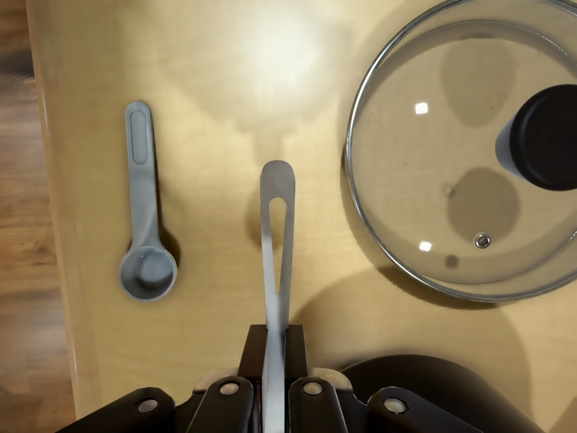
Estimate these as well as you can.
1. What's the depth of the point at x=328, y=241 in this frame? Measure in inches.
9 inches
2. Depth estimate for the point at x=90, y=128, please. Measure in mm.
236 millimetres
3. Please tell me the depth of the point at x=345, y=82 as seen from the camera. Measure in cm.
23 centimetres
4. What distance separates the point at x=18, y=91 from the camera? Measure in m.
0.99 metres
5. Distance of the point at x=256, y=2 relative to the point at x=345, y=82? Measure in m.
0.09 metres
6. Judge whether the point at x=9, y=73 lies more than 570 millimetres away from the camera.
yes
